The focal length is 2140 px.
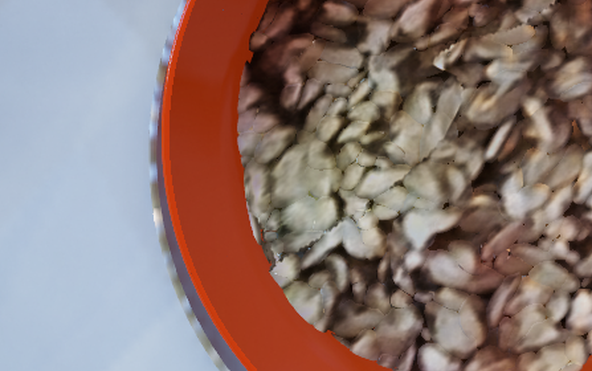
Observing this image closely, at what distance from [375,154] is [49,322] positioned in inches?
3.30

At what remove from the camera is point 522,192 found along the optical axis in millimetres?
378

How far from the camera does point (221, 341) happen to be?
36.3cm

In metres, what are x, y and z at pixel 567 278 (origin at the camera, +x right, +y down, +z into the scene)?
(0.048, 0.017, 0.381)

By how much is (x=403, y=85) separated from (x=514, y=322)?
1.86 inches

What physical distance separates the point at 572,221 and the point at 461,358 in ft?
0.10

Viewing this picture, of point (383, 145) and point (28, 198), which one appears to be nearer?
point (383, 145)

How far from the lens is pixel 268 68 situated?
0.38m

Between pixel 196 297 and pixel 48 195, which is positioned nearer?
pixel 196 297

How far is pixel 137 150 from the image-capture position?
0.42 m

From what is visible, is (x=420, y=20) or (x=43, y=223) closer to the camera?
(x=420, y=20)

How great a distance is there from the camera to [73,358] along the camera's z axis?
42.4 cm

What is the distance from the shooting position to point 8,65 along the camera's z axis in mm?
428

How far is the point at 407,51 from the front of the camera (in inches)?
14.87

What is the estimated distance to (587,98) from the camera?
376 millimetres

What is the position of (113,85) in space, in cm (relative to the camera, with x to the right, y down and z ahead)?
(-3.6, -2.0, 42.5)

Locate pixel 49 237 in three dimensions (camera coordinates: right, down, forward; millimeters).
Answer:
(-49, 10, 425)

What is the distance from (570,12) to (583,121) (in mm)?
19

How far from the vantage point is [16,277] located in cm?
42.6

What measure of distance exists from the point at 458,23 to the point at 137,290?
9.0 centimetres

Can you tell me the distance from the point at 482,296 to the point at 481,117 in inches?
1.28
